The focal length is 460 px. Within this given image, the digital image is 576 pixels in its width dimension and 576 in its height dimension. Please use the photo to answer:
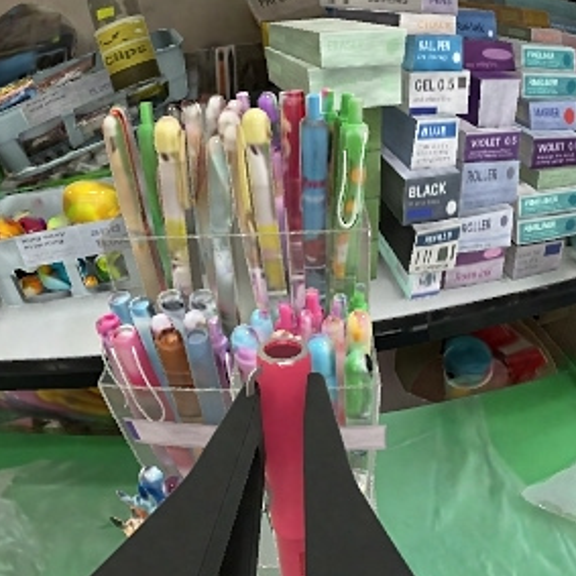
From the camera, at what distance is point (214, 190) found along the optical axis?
0.214 metres

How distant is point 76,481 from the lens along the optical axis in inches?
17.19

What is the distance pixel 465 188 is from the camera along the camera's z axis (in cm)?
35.3

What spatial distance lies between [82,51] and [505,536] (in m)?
0.907

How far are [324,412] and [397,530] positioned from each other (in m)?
0.368

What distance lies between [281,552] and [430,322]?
304mm

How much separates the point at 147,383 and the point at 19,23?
0.626 metres

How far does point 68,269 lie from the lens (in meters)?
0.403

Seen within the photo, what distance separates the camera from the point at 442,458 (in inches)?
17.17

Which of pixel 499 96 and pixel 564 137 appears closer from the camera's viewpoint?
pixel 499 96

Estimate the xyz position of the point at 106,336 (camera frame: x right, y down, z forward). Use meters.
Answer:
(-0.080, 0.024, 0.195)

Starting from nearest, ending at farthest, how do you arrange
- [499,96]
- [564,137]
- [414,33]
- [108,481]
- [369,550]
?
1. [369,550]
2. [414,33]
3. [499,96]
4. [564,137]
5. [108,481]

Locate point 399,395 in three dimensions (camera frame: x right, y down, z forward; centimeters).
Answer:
(23.5, 23.7, 96.5)

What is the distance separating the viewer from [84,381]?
37.8 cm

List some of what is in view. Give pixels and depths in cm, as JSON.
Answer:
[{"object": "grey container", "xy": [1, 131], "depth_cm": 44.3}]

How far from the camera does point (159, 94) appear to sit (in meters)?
0.521

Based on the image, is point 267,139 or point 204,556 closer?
point 204,556

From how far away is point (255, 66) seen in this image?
2.125 ft
